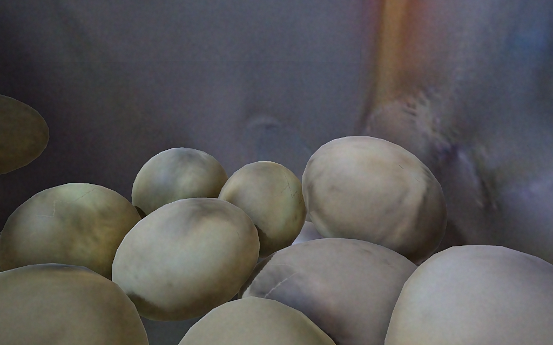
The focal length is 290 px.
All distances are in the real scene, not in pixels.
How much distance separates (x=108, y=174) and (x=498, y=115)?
0.187 metres

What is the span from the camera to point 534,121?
0.068 metres

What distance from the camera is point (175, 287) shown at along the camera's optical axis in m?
0.064

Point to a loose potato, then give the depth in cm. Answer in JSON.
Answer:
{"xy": [404, 197], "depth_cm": 7.6}

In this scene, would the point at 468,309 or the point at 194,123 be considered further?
the point at 194,123

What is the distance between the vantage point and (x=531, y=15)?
2.46 inches

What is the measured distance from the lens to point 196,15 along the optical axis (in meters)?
0.132

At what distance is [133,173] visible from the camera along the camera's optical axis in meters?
0.174

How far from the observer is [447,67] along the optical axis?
0.296ft

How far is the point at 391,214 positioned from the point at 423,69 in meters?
0.057

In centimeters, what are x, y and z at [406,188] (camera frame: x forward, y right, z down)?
(7.6, 3.5, 0.4)

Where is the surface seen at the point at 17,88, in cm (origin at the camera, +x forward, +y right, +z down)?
(13.9, -12.6, -4.1)

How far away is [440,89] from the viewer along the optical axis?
0.311 ft

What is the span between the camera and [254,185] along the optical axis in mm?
88

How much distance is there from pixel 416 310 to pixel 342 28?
4.85 inches

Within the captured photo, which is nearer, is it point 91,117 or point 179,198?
point 179,198

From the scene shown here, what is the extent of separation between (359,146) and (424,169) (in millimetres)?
19

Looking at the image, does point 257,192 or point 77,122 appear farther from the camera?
point 77,122
